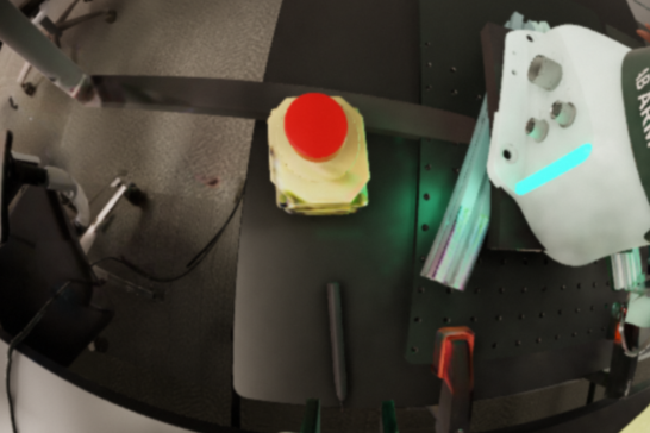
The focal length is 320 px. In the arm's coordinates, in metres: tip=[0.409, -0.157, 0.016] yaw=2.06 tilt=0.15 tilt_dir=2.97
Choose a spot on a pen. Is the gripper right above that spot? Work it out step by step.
Pen: at (337, 352)
Going straight down, the gripper lands at: (342, 358)
Gap right in the picture ≈ -0.004 m
Gap up in the picture ≈ 0.005 m
Picture right, in the arm's axes = (cos(yaw), sin(yaw)) = (cos(2.06), sin(2.06)) = (-0.470, 0.883)
Picture up, in the arm's axes = (-sin(yaw), cos(yaw)) = (-0.883, -0.470)
Move = gap right × picture right + gap up × picture up = -0.004 × (-0.470, 0.883) + 0.005 × (-0.883, -0.470) = (-0.003, -0.006) m
Target = tip + move = (0.409, -0.157) + (-0.003, -0.006) = (0.406, -0.163) m
Length of the move = √((-0.003)² + (-0.006)²) = 0.007 m
Lined up (within 0.02 m)? 0.007 < 0.02, so yes
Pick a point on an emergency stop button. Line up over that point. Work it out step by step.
Emergency stop button: at (298, 131)
Going straight down, the gripper lands at: (342, 358)
Gap right in the picture ≈ -0.029 m
Gap up in the picture ≈ 0.154 m
Picture right, in the arm's axes = (cos(yaw), sin(yaw)) = (cos(2.06), sin(2.06)) = (-0.470, 0.883)
Picture up, in the arm's axes = (-sin(yaw), cos(yaw)) = (-0.883, -0.470)
Move = gap right × picture right + gap up × picture up = -0.029 × (-0.470, 0.883) + 0.154 × (-0.883, -0.470) = (-0.122, -0.098) m
Target = tip + move = (0.409, -0.157) + (-0.122, -0.098) = (0.287, -0.255) m
Length of the move = √((-0.122)² + (-0.098)²) = 0.156 m
Lined up already (within 0.02 m)? 0.156 ≥ 0.02, so no
